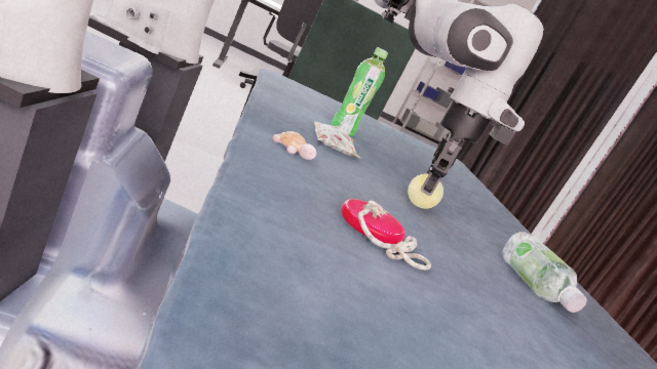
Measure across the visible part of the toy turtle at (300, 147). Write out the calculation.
Real size ≈ 7.2 cm
Opposite edges: (281, 133), (313, 157)
Size in pixels = √((313 - 281)² + (157 - 133)²) = 40 px
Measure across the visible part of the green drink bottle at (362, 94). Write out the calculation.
Real size ≈ 5.8 cm
Opposite edges: (349, 88), (371, 99)
Size in pixels = √((371 - 349)² + (99 - 88)²) = 25 px
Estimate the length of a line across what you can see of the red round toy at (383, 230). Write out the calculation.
Real size ≈ 14.8 cm
Opposite edges: (347, 200), (429, 268)
Size in pixels = √((429 - 347)² + (268 - 200)²) = 107 px
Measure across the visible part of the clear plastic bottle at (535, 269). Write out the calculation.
Real size ≈ 6.5 cm
Opposite edges: (524, 280), (553, 252)
Size in pixels = √((553 - 524)² + (280 - 252)²) = 40 px
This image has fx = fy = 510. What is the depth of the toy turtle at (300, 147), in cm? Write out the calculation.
Depth = focal length × real size / size in pixels = 510 × 7.2 / 40 = 91.8 cm
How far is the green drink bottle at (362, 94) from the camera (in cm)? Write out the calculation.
Depth = focal length × real size / size in pixels = 510 × 5.8 / 25 = 118.3 cm
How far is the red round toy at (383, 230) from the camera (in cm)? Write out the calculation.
Depth = focal length × real size / size in pixels = 510 × 14.8 / 107 = 70.5 cm
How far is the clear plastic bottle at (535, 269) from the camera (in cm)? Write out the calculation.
Depth = focal length × real size / size in pixels = 510 × 6.5 / 40 = 82.9 cm
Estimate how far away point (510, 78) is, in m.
0.841
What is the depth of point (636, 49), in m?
1.268
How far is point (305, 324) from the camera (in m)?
0.439
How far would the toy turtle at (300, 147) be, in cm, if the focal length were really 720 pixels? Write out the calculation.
Depth = focal length × real size / size in pixels = 720 × 7.2 / 40 = 129.6 cm
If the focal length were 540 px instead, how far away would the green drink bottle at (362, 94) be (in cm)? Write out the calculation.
Depth = focal length × real size / size in pixels = 540 × 5.8 / 25 = 125.3 cm
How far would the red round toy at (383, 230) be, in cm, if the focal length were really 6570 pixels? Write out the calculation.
Depth = focal length × real size / size in pixels = 6570 × 14.8 / 107 = 908.7 cm
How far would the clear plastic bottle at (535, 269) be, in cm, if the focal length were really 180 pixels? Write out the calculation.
Depth = focal length × real size / size in pixels = 180 × 6.5 / 40 = 29.2 cm
